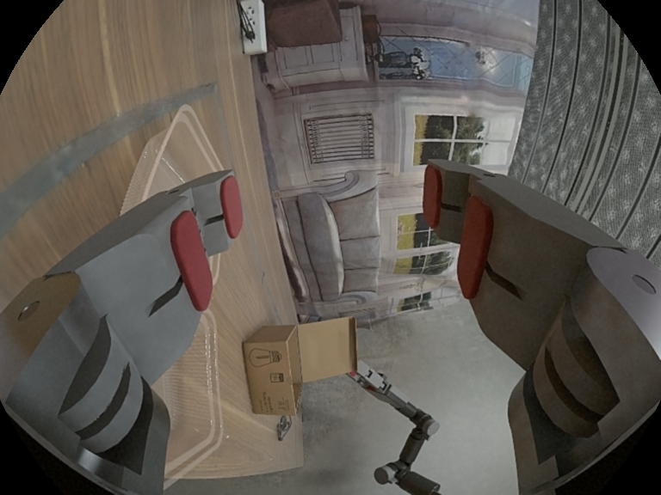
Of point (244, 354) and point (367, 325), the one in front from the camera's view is point (244, 354).
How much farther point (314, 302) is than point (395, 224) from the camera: 30.8 centimeters.
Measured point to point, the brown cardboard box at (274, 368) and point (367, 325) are 98.2 centimeters apart.
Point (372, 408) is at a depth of 103.9 centimeters.
